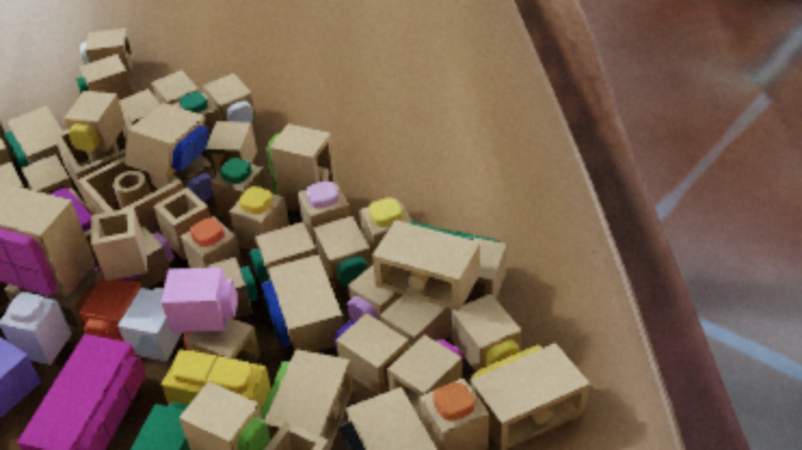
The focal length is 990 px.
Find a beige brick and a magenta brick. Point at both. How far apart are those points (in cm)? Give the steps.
Beige brick: at (39, 258), depth: about 17.5 cm
Magenta brick: at (78, 409), depth: about 16.5 cm
Difference in the image plane: about 2.7 cm
Depth difference = 17.5 - 16.5 = 1.0 cm
Total distance = sqrt(difference in the image plane^2 + depth difference^2) = sqrt(2.7^2 + 1.0^2) = 2.9 cm
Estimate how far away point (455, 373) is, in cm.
16.3
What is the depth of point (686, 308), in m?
0.20
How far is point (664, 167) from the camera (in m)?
0.89
